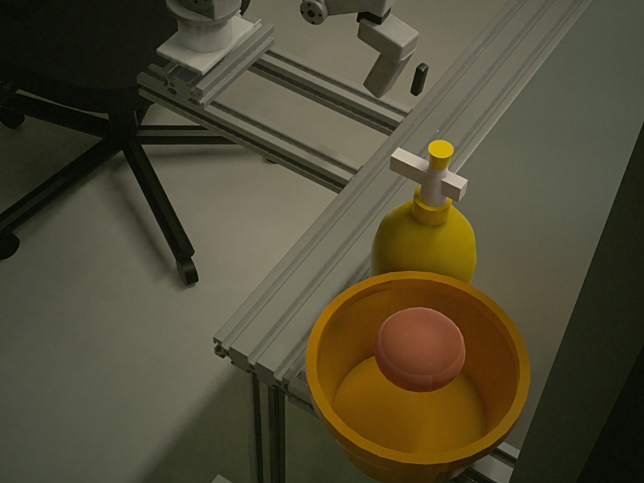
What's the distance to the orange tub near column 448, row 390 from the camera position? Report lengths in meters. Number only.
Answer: 0.91
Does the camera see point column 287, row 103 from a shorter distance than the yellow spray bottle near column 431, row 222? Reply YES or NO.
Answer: NO
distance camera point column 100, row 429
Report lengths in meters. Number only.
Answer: 1.73
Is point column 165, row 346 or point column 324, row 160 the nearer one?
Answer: point column 324, row 160
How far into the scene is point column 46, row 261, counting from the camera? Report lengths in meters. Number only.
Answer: 1.96
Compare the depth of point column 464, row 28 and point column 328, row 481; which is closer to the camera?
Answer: point column 328, row 481
